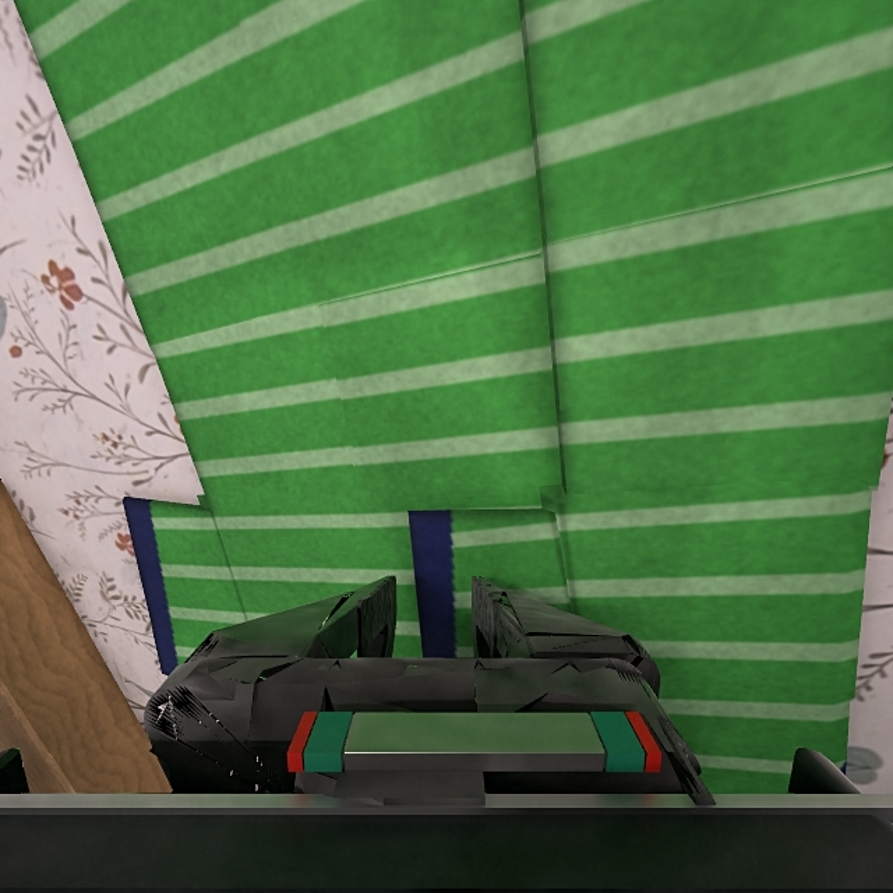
How far laterally do the gripper fingers have to travel to be aligned with the spot at x=272, y=2? Use a full sentence.
In the left-right direction, the spot at x=272, y=2 is displaced from the claw by 4.5 cm to the left.
2 cm forward along the gripper axis — would that still leave it short of the spot at x=123, y=410? Answer yes or no.
yes
Must the end effector translate rightward to align with the spot at x=180, y=648? Answer yes or no.
no
Quick one: depth of the spot at x=180, y=648? Use a full sentence.
In this image, the depth of the spot at x=180, y=648 is roughly 21.3 cm.
Sideways adjustment for the spot at x=123, y=410? Use a full sentence.
In the left-right direction, the spot at x=123, y=410 is displaced from the claw by 14.2 cm to the left.
By how much should the gripper move forward to bring its tips level with the spot at x=272, y=2? Use a full sentence.
The gripper's remaining advance to be level with the spot at x=272, y=2 is 0.6 cm.
